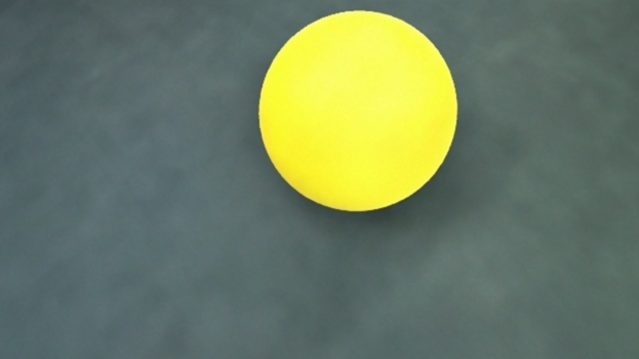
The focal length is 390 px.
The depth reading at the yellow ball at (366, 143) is 8.0 centimetres.
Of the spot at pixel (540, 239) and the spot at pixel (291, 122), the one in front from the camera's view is the spot at pixel (291, 122).
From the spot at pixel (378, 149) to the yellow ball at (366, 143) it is 0.3 centimetres.
